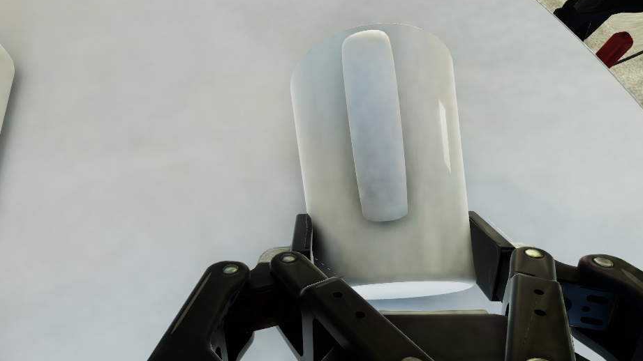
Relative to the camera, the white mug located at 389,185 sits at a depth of 115 mm.
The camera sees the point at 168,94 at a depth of 242 mm.
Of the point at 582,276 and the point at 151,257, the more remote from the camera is the point at 151,257.
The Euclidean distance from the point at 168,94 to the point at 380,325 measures 218 mm.
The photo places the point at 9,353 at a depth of 166 mm.
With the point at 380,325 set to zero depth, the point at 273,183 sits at 127 mm.
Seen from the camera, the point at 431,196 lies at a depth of 132 mm.
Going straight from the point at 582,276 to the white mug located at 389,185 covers 67 mm.
